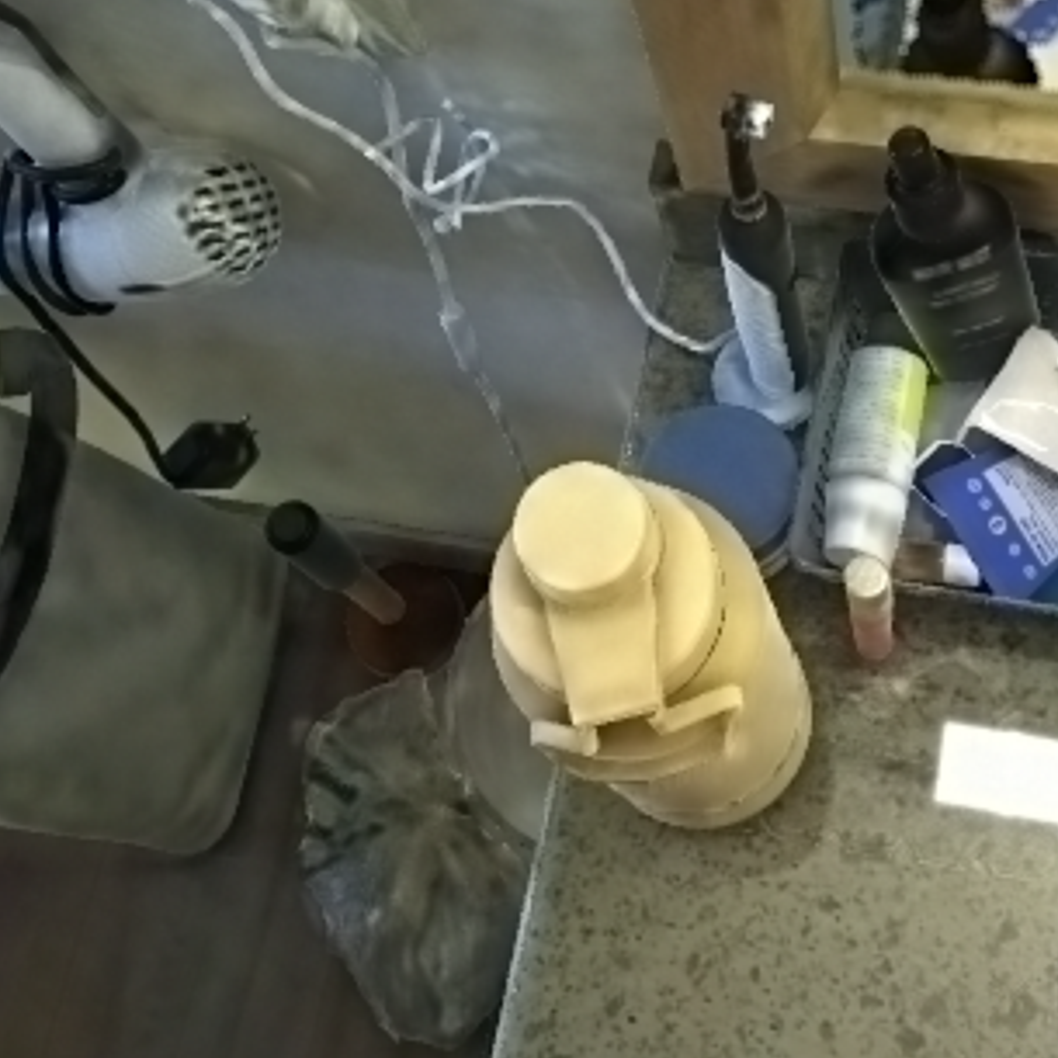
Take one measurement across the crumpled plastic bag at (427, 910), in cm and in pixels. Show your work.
True size ≈ 30.4 cm
Edges: (326, 718), (485, 1019)
Apparent size = √((485 − 326)² + (1019 − 718)²) = 340 px
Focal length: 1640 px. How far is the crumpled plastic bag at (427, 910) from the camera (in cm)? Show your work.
Distance from the camera = focal length × true size ÷ apparent size = 1640 × 30.4 ÷ 340 = 146.6 cm
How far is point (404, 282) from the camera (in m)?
0.952
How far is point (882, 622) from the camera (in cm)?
64.9
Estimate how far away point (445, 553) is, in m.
1.564
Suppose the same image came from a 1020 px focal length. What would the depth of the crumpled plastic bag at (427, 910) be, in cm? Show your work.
Distance from the camera = focal length × true size ÷ apparent size = 1020 × 30.4 ÷ 340 = 91.2 cm
